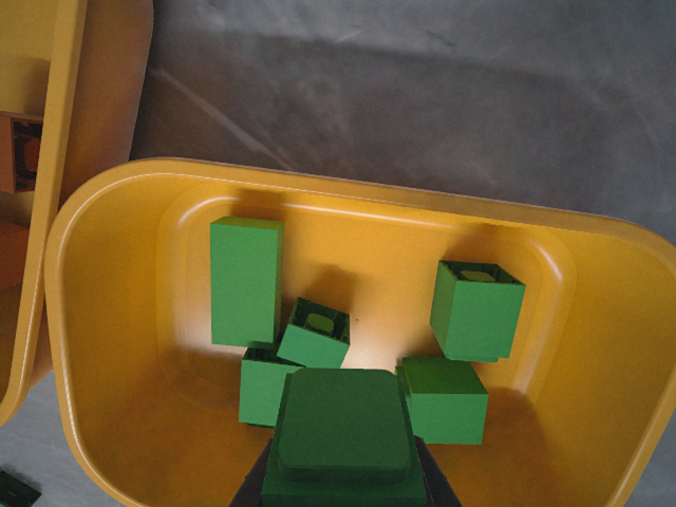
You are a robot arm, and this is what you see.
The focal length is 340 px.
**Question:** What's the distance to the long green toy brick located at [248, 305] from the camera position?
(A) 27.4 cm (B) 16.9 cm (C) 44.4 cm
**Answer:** B

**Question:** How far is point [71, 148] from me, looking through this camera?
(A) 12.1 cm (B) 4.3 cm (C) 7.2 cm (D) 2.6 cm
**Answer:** A

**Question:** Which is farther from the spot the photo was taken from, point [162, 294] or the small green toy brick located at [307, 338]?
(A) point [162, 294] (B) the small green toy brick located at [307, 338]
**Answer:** A

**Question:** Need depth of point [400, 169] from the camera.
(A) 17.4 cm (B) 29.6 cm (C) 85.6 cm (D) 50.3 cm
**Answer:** A

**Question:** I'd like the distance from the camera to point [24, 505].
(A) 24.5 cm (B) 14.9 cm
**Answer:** A

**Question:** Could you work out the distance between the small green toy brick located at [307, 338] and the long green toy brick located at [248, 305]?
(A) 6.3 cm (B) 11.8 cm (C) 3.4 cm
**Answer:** C

